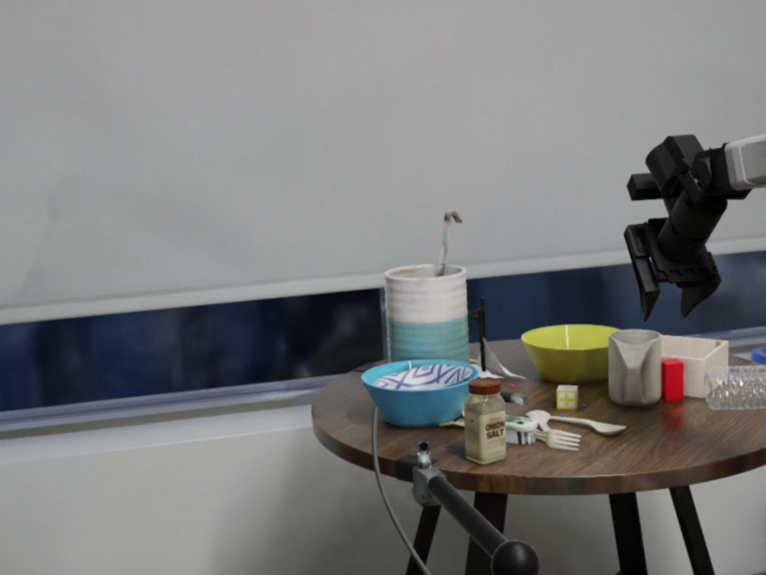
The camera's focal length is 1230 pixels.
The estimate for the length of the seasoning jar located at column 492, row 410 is 0.1 m.
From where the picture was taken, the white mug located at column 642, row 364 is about 1.8 m away.
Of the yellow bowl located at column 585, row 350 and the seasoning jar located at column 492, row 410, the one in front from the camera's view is the seasoning jar.
